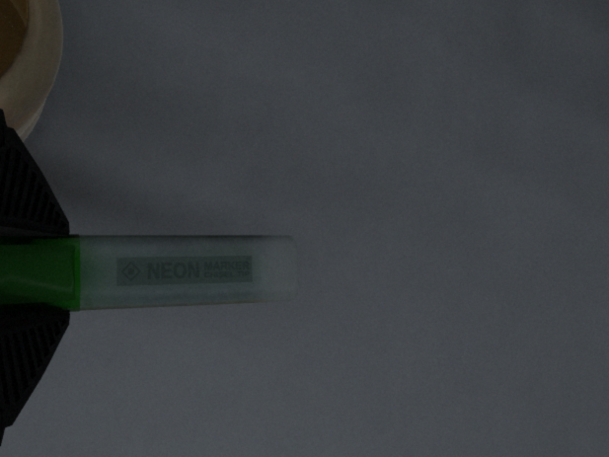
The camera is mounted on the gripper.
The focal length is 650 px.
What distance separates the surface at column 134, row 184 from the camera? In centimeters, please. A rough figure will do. 34 centimeters
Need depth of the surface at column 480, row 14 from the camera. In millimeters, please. 458 millimeters
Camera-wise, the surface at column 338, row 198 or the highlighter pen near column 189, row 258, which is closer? the highlighter pen near column 189, row 258
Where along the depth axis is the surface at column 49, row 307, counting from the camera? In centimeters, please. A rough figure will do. 19 centimeters
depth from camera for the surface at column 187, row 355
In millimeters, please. 348 millimeters
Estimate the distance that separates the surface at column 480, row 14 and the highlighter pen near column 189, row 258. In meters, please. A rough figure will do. 0.33 meters
